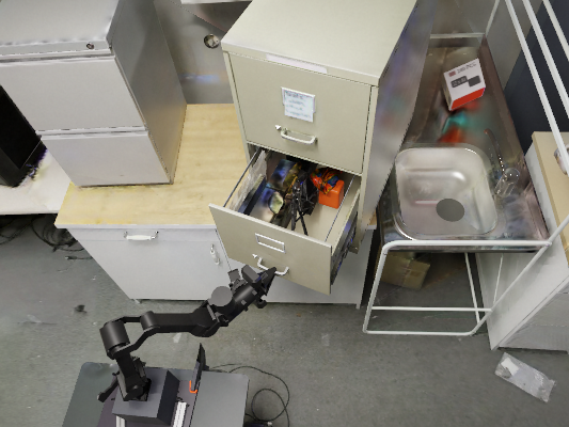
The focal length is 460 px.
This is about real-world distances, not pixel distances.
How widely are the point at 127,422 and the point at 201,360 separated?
0.300 m

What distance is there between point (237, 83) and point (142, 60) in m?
0.554

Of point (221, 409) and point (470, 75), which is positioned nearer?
point (221, 409)

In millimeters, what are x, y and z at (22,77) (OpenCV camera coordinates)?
(-777, -405, 1355)

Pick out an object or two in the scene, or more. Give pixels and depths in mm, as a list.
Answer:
- gray file cabinet (115,78): 1357 mm
- clear bag (531,377): 2184 mm
- counter cupboard door (149,259): 2030 mm

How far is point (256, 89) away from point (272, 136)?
0.530 ft

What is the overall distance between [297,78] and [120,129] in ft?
2.486

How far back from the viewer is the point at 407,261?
89.01 inches

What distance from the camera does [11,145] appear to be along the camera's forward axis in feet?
6.681

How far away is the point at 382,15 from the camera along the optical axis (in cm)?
107.0

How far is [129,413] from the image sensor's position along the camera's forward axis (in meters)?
1.360

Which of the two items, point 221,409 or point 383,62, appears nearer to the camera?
point 383,62

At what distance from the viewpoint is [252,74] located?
110.0cm

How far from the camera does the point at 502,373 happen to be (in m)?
2.203

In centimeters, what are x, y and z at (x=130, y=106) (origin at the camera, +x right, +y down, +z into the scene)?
(-48.9, -34.1, 145.0)

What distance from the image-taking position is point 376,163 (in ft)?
4.341

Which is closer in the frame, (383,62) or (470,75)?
(383,62)

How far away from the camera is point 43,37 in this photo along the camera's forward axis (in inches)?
50.04
